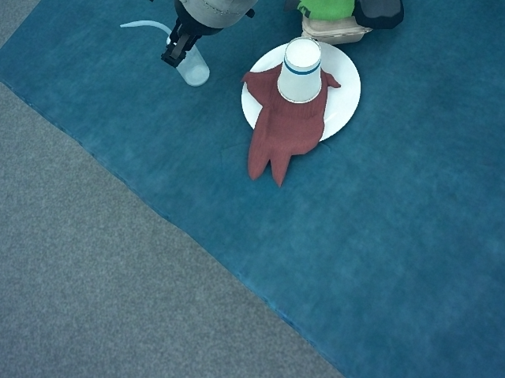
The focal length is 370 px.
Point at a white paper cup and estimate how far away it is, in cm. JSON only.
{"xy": [293, 83], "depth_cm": 56.3}
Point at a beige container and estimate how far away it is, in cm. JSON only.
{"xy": [329, 40], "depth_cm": 64.3}
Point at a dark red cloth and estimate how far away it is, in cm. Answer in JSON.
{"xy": [279, 131], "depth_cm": 61.8}
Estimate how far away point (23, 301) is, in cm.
150.9
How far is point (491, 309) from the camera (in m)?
0.495
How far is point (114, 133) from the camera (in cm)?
72.1
